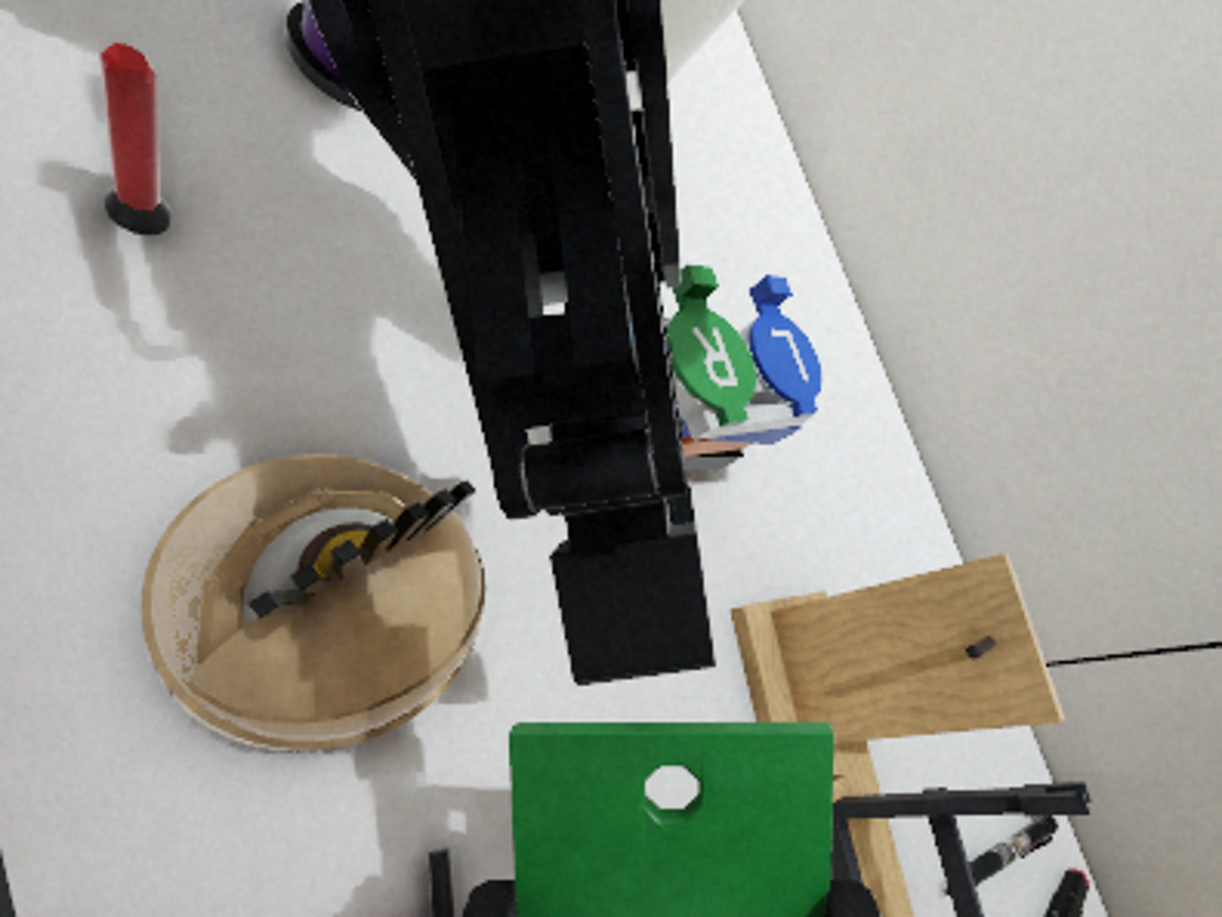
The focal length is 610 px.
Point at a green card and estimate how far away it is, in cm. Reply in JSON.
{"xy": [643, 893], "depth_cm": 10.4}
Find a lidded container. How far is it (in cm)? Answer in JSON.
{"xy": [769, 353], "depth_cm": 25.8}
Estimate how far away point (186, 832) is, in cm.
16.1
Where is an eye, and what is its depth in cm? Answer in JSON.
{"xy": [390, 612], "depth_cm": 15.2}
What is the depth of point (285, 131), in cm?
23.6
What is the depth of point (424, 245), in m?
0.26
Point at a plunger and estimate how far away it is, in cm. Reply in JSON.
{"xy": [131, 72], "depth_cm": 15.3}
